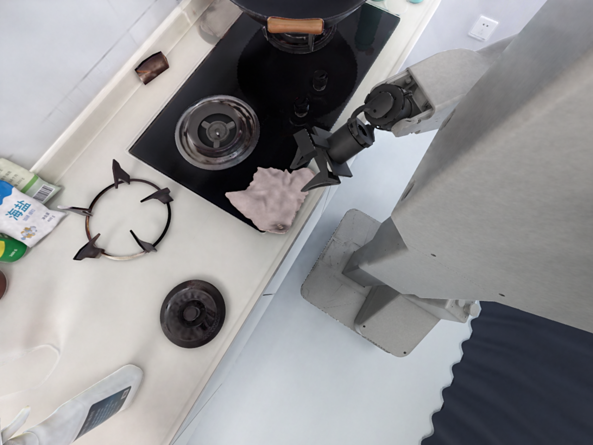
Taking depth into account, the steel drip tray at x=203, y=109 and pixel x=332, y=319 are 1.170 m apart.
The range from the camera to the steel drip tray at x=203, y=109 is 0.716 m.
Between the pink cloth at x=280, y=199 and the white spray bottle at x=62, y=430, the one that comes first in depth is the white spray bottle.
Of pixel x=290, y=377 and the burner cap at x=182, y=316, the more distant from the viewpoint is pixel x=290, y=377.
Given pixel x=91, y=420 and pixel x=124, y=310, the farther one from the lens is pixel x=124, y=310.
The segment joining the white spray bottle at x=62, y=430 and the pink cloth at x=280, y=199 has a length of 0.517 m.
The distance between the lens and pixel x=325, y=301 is 1.229 m.
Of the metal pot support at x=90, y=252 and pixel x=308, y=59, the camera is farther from pixel x=308, y=59.
